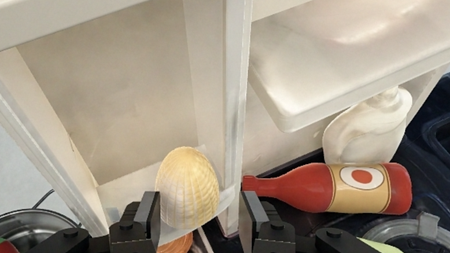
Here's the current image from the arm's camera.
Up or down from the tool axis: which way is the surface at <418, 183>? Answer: down
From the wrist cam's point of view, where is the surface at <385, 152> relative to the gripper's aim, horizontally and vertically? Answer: 12.5 cm to the right, 0.6 cm up
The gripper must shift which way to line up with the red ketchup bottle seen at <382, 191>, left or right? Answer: right
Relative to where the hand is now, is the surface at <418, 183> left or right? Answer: right
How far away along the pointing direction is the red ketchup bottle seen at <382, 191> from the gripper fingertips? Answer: 7.1 cm
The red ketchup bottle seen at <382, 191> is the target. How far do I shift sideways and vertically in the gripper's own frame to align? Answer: 11.6 cm to the right, 1.4 cm down
